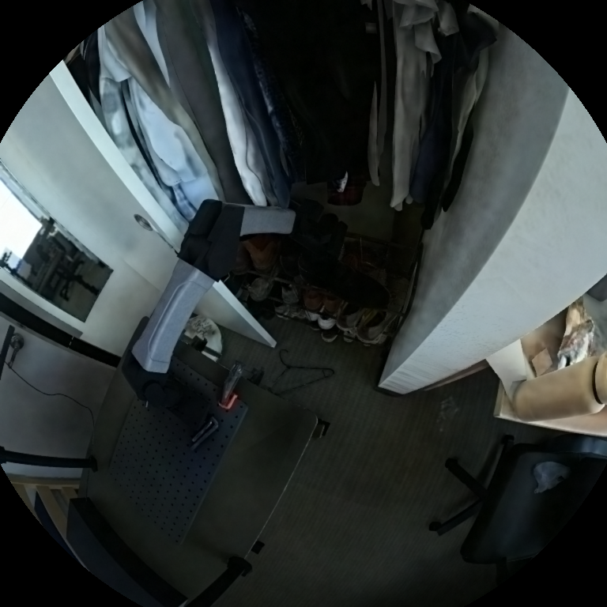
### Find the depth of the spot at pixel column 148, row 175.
40.5 centimetres

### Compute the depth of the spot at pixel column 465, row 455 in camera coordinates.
82.7 centimetres

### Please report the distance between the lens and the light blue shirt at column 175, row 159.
38.4 centimetres

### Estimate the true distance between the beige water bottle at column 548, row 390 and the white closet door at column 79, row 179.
113.9 centimetres

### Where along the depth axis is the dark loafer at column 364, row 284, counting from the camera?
70.5 centimetres

